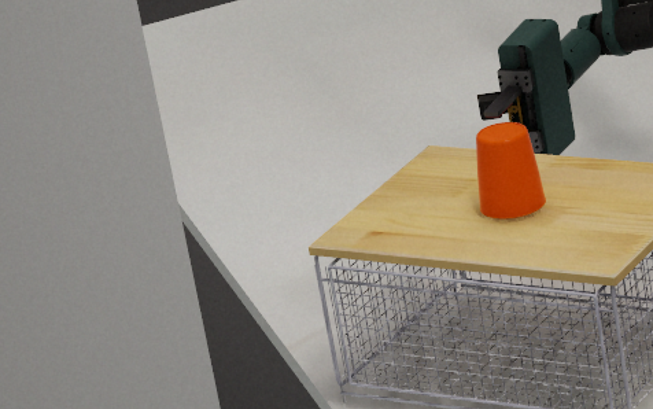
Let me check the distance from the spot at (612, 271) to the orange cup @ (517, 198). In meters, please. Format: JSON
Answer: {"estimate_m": 0.18}
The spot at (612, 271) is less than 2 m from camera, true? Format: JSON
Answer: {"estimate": false}
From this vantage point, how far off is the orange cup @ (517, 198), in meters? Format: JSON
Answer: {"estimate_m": 3.31}
